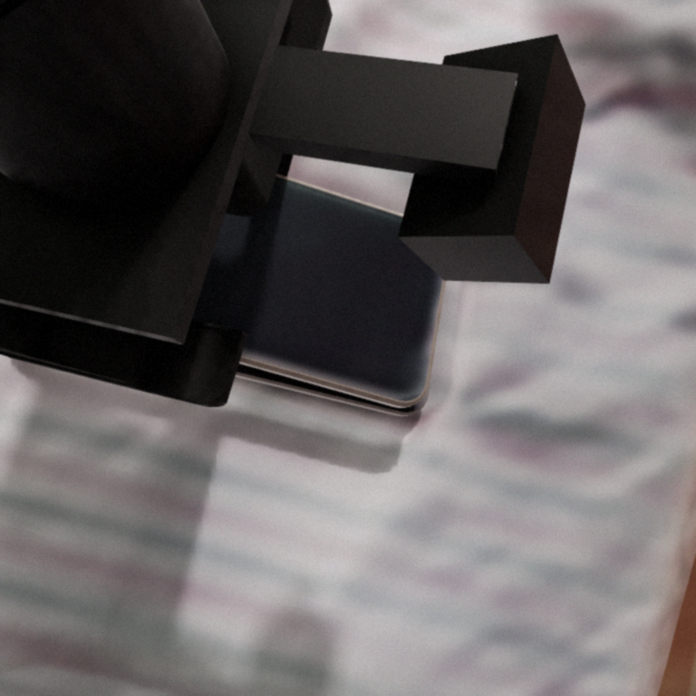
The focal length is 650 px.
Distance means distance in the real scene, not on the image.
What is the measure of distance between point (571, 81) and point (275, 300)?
0.137 metres

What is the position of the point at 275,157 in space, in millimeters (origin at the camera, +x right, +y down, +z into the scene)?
(-19, -50, 169)

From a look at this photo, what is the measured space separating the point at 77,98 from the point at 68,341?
71mm

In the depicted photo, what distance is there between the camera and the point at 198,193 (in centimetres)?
14.1

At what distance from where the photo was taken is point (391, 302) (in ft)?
0.819

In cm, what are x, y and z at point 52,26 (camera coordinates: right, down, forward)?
(-4.4, -4.8, 9.7)

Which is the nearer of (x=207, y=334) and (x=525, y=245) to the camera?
(x=525, y=245)

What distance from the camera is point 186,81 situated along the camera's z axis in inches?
4.97

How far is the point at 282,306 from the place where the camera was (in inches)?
9.53

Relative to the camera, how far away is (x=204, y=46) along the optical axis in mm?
131

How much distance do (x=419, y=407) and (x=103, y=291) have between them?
0.154 meters

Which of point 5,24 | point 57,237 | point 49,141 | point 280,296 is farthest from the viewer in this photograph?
point 280,296

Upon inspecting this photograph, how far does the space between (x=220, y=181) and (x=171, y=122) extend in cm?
1.7

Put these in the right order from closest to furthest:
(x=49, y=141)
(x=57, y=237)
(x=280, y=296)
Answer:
1. (x=49, y=141)
2. (x=57, y=237)
3. (x=280, y=296)

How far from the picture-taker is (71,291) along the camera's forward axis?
5.52 inches

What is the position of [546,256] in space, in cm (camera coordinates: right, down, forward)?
(4.0, -1.8, 12.9)

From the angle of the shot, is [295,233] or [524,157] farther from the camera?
[295,233]

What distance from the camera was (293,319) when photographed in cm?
24.2

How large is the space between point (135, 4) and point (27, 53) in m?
0.020

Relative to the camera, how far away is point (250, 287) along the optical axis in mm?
241

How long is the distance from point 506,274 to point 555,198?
18 mm

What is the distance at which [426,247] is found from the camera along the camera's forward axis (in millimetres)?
130

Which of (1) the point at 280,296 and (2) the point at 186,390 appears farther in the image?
(1) the point at 280,296
